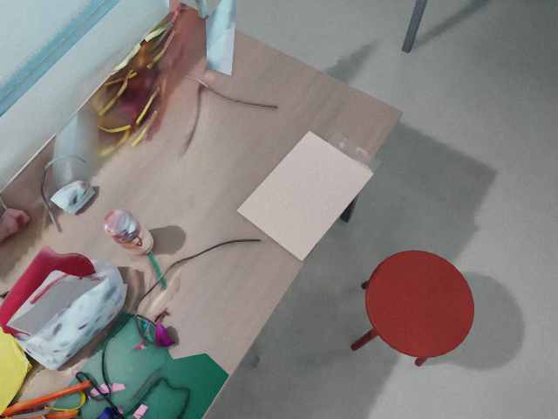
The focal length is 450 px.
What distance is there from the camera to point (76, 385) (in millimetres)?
971

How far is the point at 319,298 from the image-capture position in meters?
1.788

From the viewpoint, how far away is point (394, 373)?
5.483 feet

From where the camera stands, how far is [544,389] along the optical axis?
1631 mm

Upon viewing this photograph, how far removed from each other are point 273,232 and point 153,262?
0.301m

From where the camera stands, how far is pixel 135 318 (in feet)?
3.339

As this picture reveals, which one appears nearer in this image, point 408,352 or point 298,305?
point 408,352

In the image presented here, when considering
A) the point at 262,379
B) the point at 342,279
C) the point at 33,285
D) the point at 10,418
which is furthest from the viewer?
the point at 342,279

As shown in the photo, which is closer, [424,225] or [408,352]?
[408,352]

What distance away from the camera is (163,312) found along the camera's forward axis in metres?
1.029

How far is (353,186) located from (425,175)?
956 mm

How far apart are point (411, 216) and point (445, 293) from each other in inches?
24.47

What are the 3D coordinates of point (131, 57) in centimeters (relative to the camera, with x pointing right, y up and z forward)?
(-43.5, 44.7, 130.9)

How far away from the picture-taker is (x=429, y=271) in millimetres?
1356

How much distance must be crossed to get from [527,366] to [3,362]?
1.701 m

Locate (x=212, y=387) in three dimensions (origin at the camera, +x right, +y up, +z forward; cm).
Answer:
(-14.6, -38.8, 97.4)

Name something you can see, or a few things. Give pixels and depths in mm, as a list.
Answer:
- pale blue sheet (221,39): 1345 mm
- yellow strips (168,27): 1353 mm
- white cardboard sheet (314,194): 1138 mm
- white basket (52,300): 1050 mm
- long orange strip (61,393): 965 mm

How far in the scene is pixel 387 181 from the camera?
1.974m
